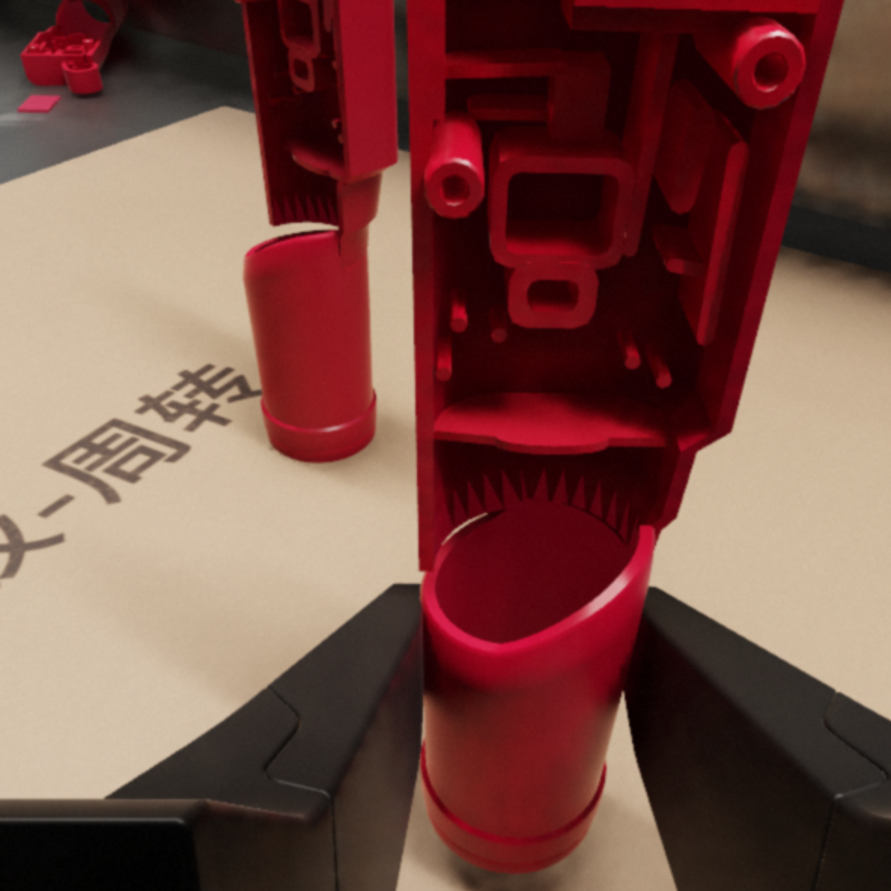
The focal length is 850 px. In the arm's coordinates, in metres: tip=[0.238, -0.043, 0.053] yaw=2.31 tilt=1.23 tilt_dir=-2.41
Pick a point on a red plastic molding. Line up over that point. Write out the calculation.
Red plastic molding: pixel (330, 158)
Going straight down, the gripper lands at: (494, 786)
Error right in the image ≈ -0.031 m
Error up in the image ≈ 0.098 m
Image right, in the arm's axes = (cos(yaw), sin(yaw)) = (cos(2.31), sin(2.31)) = (-0.674, 0.739)
Image up, in the arm's axes = (-sin(yaw), cos(yaw)) = (-0.739, -0.674)
Move = error right × image right + error up × image up = -0.031 × (-0.674, 0.739) + 0.098 × (-0.739, -0.674) = (-0.052, -0.089) m
Goal = tip + move = (0.238, -0.043) + (-0.052, -0.089) = (0.186, -0.132) m
Length of the move = √((-0.052)² + (-0.089)²) = 0.103 m
Lined up already (within 0.02 m)? 0.103 ≥ 0.02, so no
